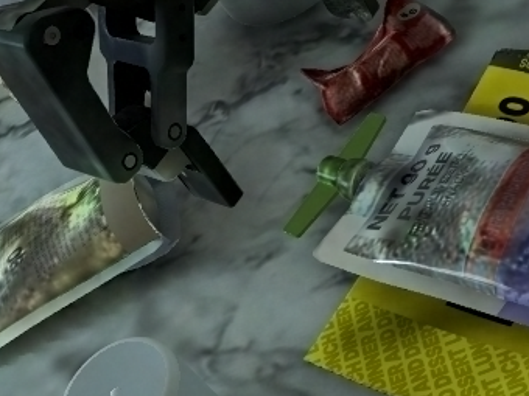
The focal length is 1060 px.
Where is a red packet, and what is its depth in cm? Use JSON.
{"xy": [425, 36], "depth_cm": 45.9}
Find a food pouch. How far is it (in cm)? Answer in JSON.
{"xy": [433, 233], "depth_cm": 36.7}
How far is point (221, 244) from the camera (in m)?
0.439
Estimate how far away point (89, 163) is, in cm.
32.2
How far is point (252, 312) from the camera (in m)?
0.409
